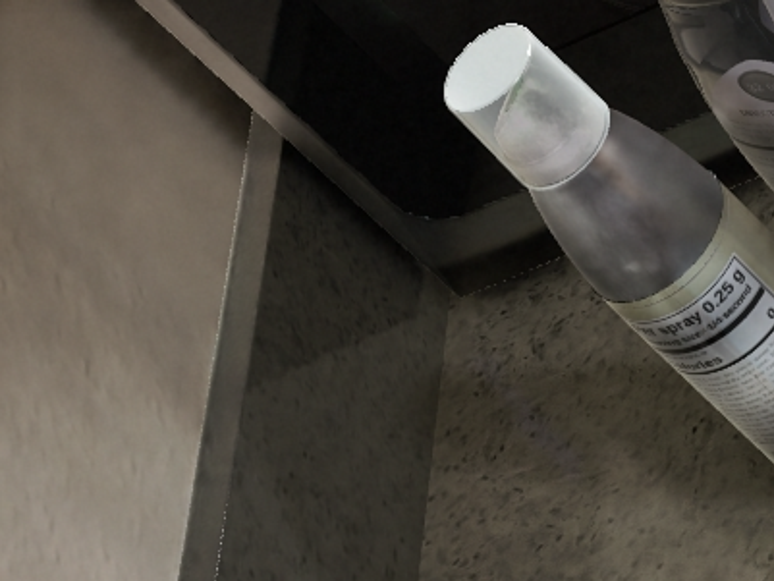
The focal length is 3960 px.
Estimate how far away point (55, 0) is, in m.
1.392
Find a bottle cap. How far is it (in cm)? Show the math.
Position in the image: (520, 97)
Edge pixels: (467, 46), (586, 165)
Apparent size = √((586 - 467)² + (165 - 46)²) = 168 px
Actual size ≈ 5.2 cm
Depth = focal length · actual size / apparent size = 3960 · 5.2 / 168 = 122.6 cm
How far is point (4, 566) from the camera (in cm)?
126.7
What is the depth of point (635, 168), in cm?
121.6
